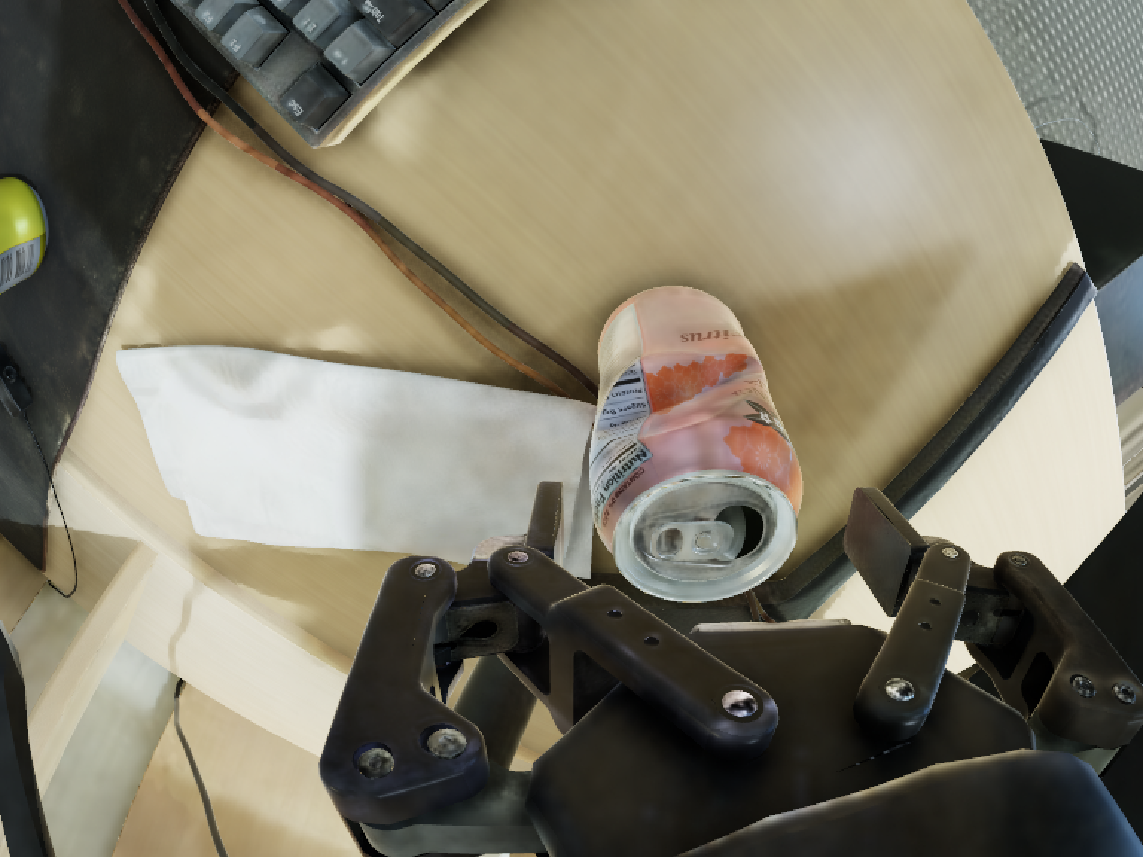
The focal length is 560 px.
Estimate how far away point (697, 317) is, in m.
0.205
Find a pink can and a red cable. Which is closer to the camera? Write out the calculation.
Pink can: at (704, 400), depth ≈ 16.8 cm
Red cable: at (404, 268), depth ≈ 23.0 cm
Depths: 16.8 < 23.0
Closer to the camera: pink can
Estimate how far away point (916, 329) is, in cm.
23.5
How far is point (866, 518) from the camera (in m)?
0.141
